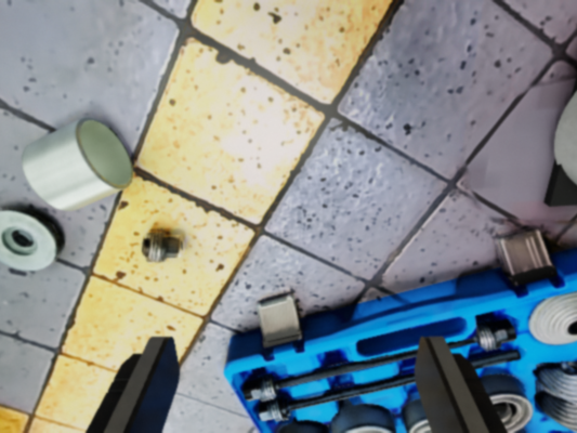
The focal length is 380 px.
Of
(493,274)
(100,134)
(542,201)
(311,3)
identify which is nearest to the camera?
(311,3)

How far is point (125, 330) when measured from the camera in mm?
512

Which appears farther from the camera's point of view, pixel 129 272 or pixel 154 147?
pixel 129 272

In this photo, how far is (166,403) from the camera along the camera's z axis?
0.411ft

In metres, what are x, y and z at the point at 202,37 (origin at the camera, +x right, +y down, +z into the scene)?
(-0.077, -0.162, 0.347)

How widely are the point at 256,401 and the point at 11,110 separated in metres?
0.451

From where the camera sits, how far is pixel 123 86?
0.368 meters

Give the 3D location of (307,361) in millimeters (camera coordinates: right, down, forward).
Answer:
(25, 181, 475)

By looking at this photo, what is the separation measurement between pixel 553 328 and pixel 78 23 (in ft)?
1.914

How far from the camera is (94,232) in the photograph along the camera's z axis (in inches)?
17.41

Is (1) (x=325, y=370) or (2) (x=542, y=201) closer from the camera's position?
(2) (x=542, y=201)

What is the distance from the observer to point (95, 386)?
563 mm

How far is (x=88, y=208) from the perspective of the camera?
1.405 ft

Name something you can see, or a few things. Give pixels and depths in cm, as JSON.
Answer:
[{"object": "large silver sleeve", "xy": [68, 179], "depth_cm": 33.5}, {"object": "dark nut", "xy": [173, 245], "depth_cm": 42.1}, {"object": "black rod", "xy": [278, 408], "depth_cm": 50.0}, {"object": "silver press disc", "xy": [0, 241], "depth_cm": 42.5}]

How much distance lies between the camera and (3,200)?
425mm

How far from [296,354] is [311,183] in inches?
8.10

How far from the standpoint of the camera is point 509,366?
47.9 centimetres

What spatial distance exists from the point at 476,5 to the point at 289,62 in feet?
0.566
